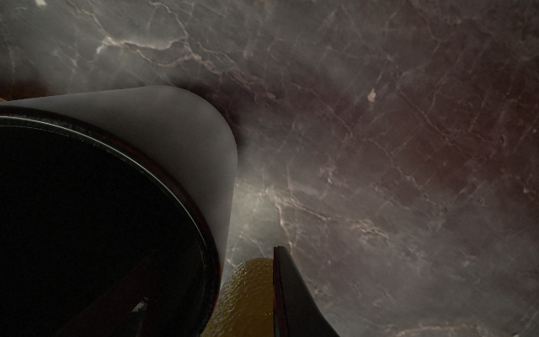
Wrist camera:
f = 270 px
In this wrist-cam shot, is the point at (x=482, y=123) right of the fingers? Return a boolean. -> True
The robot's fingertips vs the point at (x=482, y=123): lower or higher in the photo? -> Lower
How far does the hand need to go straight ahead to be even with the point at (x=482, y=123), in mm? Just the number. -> 92
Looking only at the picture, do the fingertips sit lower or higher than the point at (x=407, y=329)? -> Higher
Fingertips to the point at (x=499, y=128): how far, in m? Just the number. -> 0.181
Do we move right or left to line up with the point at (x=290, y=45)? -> right
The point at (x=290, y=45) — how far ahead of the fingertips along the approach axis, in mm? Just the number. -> 90
